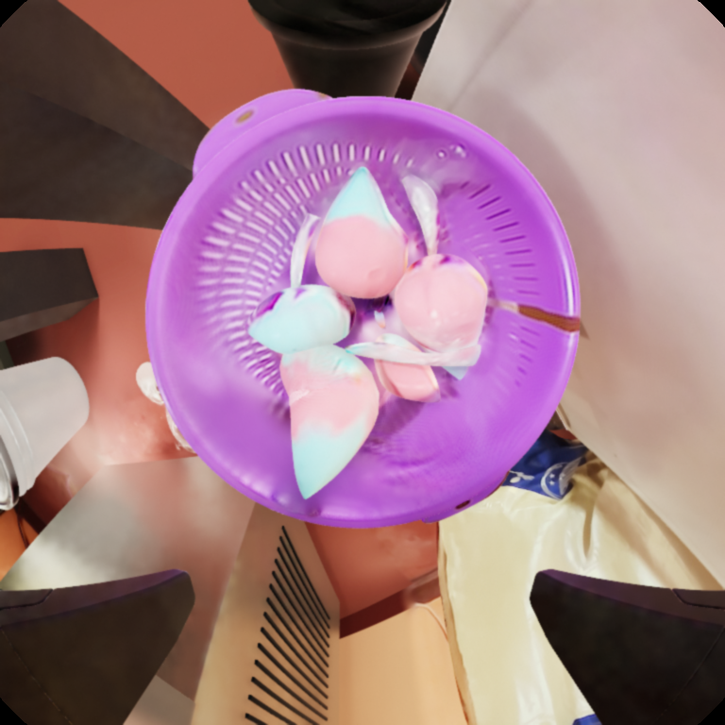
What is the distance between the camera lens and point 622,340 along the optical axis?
0.879ft

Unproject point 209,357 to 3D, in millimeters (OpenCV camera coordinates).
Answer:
(-109, -4, 225)

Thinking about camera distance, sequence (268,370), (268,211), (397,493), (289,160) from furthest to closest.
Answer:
1. (268,370)
2. (397,493)
3. (268,211)
4. (289,160)

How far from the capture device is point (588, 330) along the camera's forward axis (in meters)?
0.330

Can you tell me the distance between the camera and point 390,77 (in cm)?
40.3

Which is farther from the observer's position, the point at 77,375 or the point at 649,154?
the point at 77,375

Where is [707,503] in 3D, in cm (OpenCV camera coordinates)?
(40.0, 16.4, 22.3)

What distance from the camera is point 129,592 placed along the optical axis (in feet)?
0.146

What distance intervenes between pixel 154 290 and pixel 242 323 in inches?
3.64

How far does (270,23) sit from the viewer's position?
0.243m

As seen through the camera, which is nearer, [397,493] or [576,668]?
[576,668]

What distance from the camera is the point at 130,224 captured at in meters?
0.386

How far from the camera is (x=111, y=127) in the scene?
17.4cm

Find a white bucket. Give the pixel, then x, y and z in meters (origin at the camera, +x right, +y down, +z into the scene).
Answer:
[37,394], at (-0.757, 0.074, 0.533)

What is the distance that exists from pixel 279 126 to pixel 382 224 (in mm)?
94

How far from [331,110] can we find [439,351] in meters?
0.174

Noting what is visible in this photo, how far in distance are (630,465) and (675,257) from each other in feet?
1.554

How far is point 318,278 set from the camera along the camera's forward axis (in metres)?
0.268
